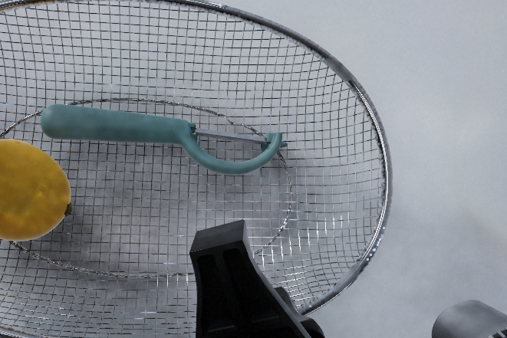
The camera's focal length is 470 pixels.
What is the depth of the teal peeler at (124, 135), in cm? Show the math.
True span ≈ 15.5 cm
Endpoints: (40, 124), (274, 156)
Span in pixels = √((274 − 40)² + (156 − 124)²) = 236 px
Distance from the camera = focal length × true span ÷ span in pixels = 470 × 15.5 ÷ 236 = 30.9 cm
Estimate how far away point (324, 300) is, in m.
0.257
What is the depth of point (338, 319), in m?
0.320
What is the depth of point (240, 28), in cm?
38.0
